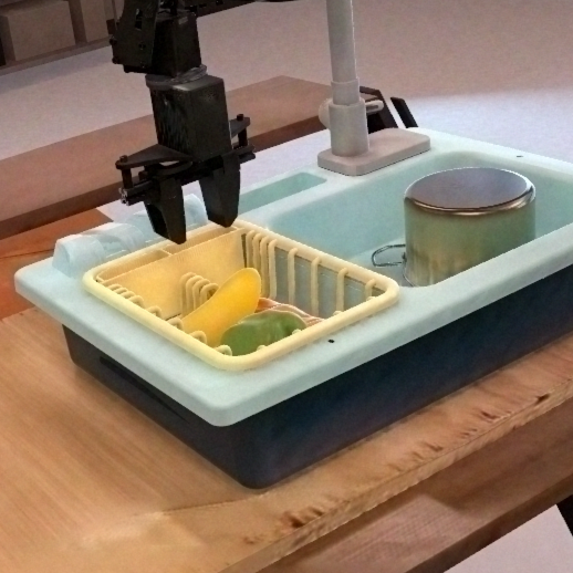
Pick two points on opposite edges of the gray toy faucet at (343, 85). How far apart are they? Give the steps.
True size ≈ 10.6 cm
Edge pixels: (327, 22), (362, 154)
Size in the image = √((362 - 327)² + (154 - 22)²) = 137 px
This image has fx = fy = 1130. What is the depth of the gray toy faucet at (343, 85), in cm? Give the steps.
Depth = focal length × true size / size in the image = 1130 × 10.6 / 137 = 87.4 cm
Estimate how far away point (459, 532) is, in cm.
62.1
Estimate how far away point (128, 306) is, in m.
0.701
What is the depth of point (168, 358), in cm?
64.7
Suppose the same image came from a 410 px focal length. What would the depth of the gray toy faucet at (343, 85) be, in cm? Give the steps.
Depth = focal length × true size / size in the image = 410 × 10.6 / 137 = 31.7 cm
